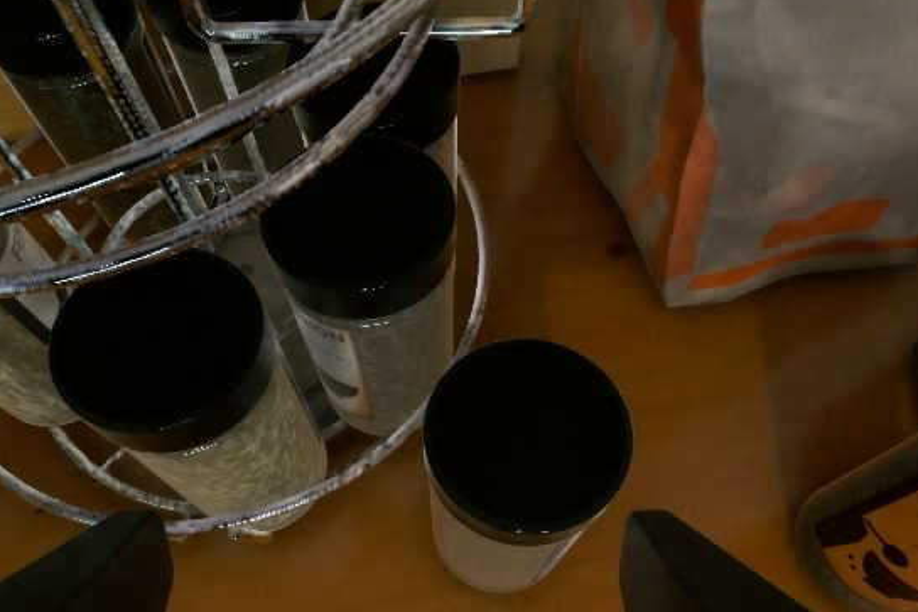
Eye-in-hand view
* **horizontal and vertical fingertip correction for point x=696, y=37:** 7.7 centimetres to the right, 5.5 centimetres up.
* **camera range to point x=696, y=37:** 18.6 centimetres.
